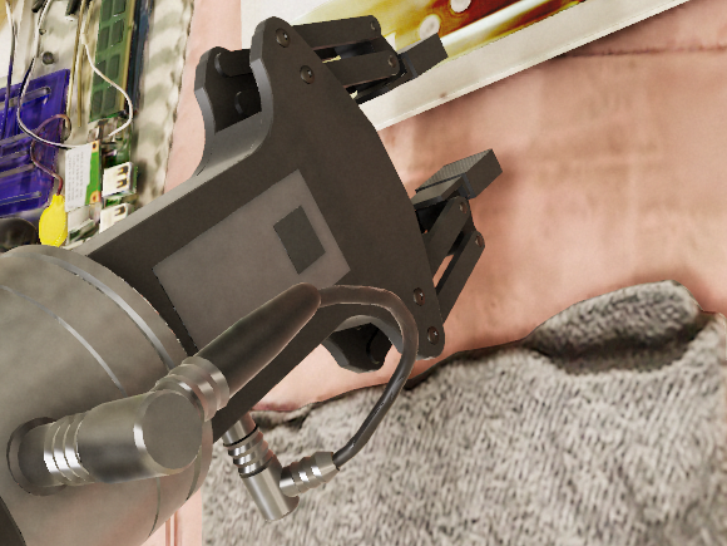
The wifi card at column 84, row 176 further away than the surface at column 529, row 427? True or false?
True.

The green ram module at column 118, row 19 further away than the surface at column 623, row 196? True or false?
True.

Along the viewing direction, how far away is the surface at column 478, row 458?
29.9 centimetres.

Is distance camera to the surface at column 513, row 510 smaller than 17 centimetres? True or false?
False.

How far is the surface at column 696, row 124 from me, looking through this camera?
28.2 centimetres.

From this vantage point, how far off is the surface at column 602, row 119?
30.2 centimetres.

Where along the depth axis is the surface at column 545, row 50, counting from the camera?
30.9 centimetres.

